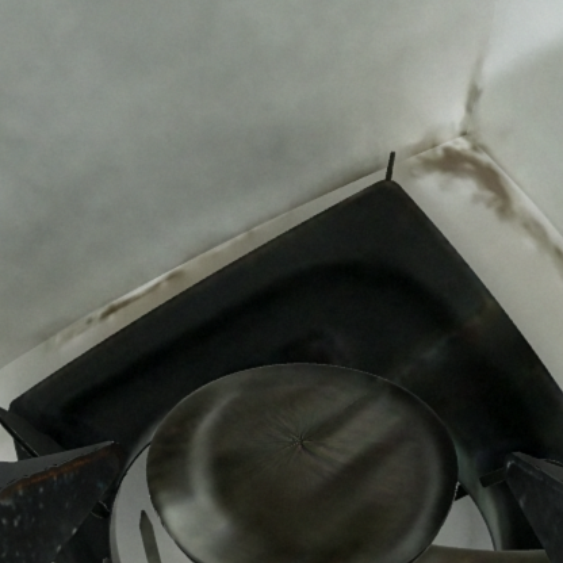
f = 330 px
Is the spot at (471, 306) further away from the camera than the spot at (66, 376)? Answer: No
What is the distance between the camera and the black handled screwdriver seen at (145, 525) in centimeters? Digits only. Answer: 9.0
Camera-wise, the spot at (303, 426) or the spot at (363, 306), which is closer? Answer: spot at (303, 426)
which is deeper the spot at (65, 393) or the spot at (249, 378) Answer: spot at (65, 393)
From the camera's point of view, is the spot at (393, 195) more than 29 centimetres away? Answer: No
